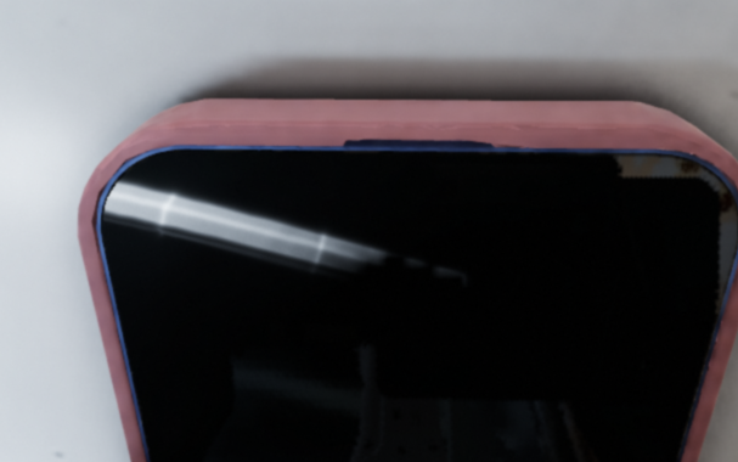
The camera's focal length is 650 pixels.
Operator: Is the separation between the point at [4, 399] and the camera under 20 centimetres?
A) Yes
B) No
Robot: A
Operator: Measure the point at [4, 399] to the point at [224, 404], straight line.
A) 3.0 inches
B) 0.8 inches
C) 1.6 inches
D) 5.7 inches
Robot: C
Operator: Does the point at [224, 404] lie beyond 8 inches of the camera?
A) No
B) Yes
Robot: A
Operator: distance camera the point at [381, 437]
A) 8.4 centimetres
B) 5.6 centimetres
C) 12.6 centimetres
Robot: A
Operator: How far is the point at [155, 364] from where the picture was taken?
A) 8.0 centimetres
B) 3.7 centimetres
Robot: A
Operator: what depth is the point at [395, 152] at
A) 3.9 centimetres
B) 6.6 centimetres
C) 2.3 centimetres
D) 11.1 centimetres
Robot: B
